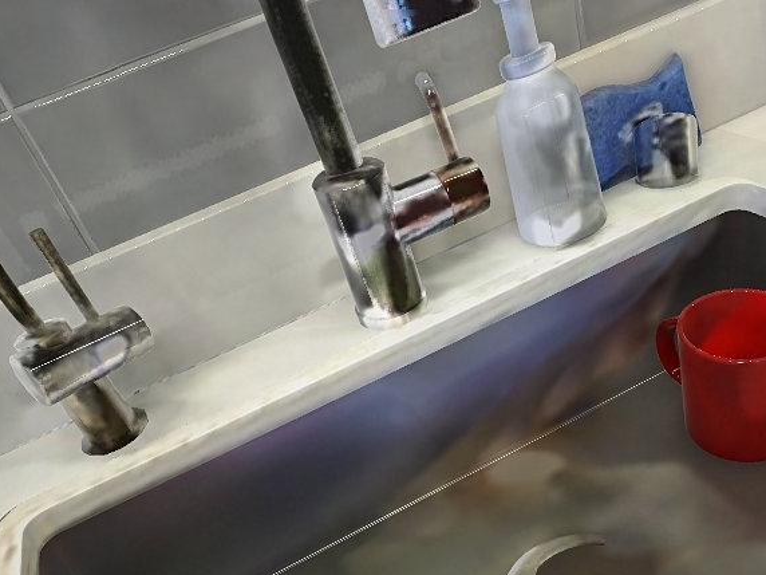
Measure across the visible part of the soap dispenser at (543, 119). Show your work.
True size ≈ 5.9 cm
Opposite edges: (498, 129), (582, 111)
Size in pixels = √((582 - 498)² + (129 - 111)²) = 86 px
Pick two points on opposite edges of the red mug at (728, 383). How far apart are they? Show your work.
True size ≈ 12.7 cm
Opposite edges: (726, 459), (732, 289)
Size in pixels = √((732 - 726)² + (459 - 289)²) = 170 px
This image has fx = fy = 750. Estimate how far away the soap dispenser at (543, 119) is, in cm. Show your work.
Distance = focal length · true size / size in pixels = 750 · 5.9 / 86 = 51.5 cm
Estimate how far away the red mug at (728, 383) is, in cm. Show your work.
Distance = focal length · true size / size in pixels = 750 · 12.7 / 170 = 56.0 cm
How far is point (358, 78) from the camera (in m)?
0.53
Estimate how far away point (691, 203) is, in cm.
56.5
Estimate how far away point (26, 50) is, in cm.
44.6
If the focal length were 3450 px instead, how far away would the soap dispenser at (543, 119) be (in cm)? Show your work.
Distance = focal length · true size / size in pixels = 3450 · 5.9 / 86 = 236.7 cm
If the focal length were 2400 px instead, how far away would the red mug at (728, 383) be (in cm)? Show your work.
Distance = focal length · true size / size in pixels = 2400 · 12.7 / 170 = 179.3 cm
